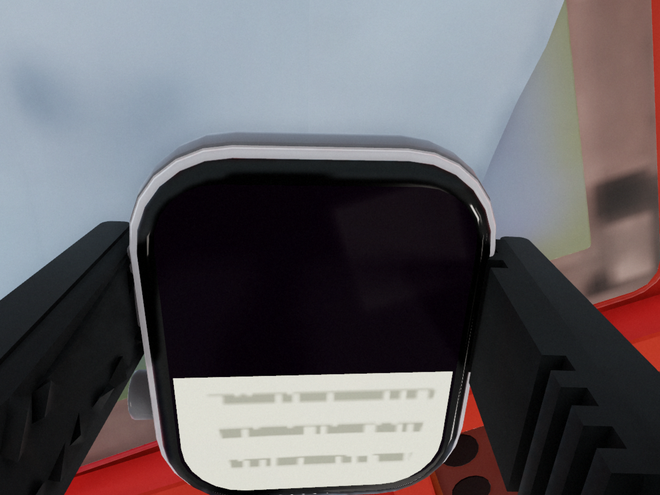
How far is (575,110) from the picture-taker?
105mm

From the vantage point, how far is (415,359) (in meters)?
0.063

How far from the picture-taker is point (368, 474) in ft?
0.231

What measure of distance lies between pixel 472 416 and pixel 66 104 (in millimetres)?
112

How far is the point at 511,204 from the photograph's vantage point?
111 millimetres

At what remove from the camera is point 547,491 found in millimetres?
40

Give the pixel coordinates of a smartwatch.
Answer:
(300, 248)

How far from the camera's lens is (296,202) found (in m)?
0.053

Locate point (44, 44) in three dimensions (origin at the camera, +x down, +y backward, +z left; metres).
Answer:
(-0.034, -0.086, 0.047)

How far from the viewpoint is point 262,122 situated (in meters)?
0.092

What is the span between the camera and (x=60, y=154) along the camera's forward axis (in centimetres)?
9.4

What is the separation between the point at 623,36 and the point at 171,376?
0.103m

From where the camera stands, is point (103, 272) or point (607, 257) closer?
point (103, 272)

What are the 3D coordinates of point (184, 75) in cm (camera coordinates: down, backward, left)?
(-2.9, -8.9, 2.5)

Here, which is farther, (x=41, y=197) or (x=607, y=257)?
(x=607, y=257)

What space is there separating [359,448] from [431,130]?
0.060 m

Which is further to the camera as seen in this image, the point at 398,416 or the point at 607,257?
the point at 607,257

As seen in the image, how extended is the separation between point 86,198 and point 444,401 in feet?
0.244
